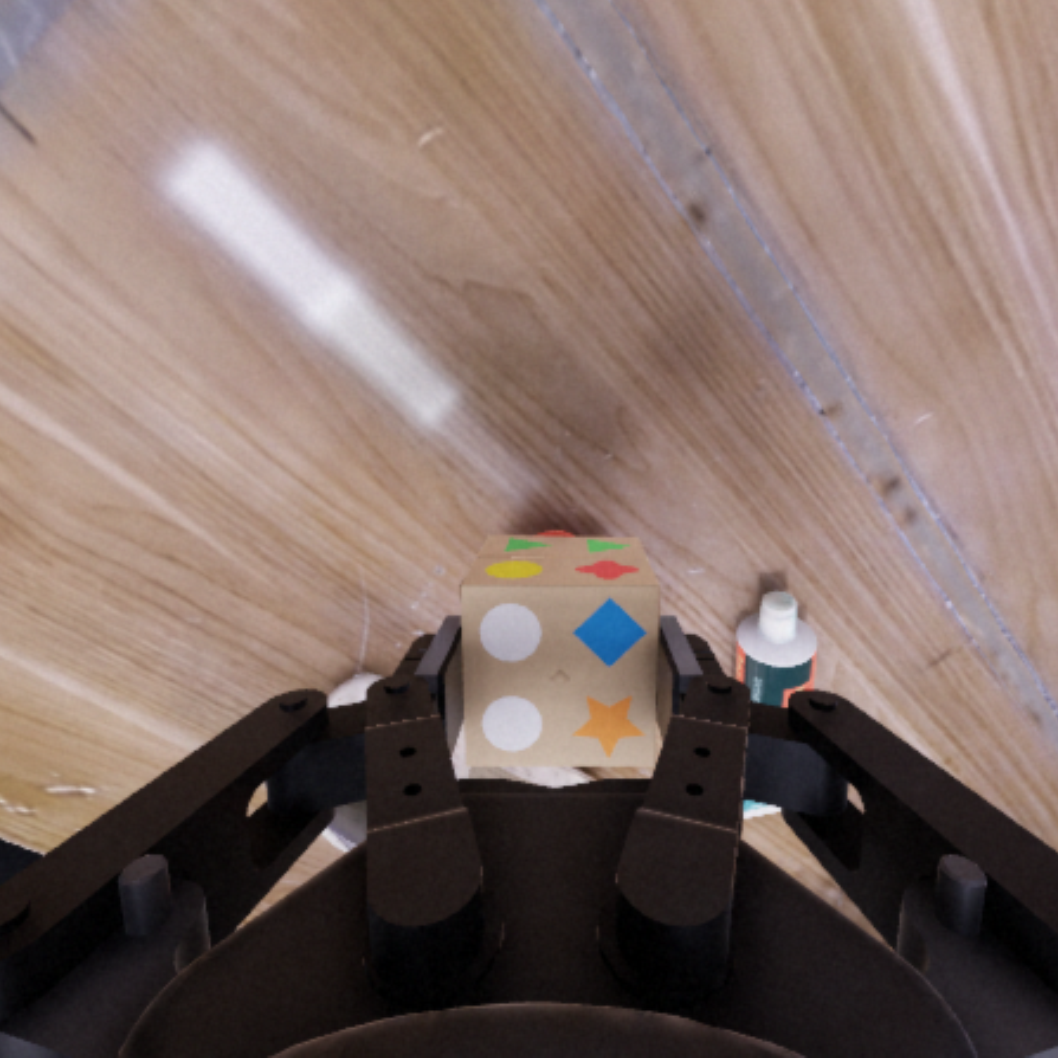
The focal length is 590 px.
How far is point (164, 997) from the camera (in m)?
0.06
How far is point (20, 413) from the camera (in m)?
0.22
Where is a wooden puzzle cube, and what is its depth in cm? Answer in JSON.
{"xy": [533, 640], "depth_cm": 14.4}
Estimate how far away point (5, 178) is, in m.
0.19
